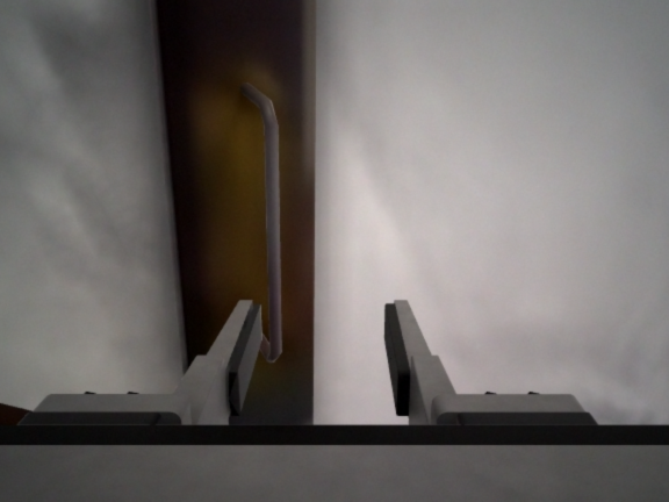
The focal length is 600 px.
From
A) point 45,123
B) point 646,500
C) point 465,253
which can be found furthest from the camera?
point 465,253

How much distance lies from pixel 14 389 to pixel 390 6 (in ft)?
0.724

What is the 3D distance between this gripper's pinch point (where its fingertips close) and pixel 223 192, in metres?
0.074

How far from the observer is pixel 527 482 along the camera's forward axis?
8.1cm

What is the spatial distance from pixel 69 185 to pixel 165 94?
56 mm

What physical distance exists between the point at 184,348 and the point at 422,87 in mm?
157

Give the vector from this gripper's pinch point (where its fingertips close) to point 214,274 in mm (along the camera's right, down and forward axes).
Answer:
(-45, -12, 55)

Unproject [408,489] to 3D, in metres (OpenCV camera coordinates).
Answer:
(0.010, 0.032, 0.080)

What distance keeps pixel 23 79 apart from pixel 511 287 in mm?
259

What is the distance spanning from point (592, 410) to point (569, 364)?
5.2cm

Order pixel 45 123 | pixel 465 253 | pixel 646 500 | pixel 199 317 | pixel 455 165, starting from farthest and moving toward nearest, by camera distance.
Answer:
pixel 465 253 > pixel 455 165 > pixel 199 317 > pixel 45 123 > pixel 646 500

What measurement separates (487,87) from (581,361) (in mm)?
203

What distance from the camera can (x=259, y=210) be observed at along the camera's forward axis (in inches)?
9.46

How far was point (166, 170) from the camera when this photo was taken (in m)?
0.230

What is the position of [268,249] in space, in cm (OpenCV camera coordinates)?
(-2.3, -0.1, 21.1)

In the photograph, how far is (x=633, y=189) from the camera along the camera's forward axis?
1.144 ft

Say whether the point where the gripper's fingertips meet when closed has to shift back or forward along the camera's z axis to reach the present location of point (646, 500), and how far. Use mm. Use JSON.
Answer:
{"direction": "back", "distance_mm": 111}

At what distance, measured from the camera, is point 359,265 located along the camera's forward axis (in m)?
0.295

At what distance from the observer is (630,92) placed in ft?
1.051

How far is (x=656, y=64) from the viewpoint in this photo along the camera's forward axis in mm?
320

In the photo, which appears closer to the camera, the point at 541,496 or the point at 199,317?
the point at 541,496

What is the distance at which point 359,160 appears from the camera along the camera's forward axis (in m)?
0.276

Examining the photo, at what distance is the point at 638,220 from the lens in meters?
0.360

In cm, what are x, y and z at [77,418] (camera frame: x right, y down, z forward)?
(-4.4, 2.9, 10.2)

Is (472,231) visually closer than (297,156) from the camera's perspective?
No

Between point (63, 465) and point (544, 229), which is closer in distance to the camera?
point (63, 465)

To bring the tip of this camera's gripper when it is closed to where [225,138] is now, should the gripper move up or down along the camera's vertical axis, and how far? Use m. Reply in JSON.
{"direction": "up", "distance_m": 0.064}
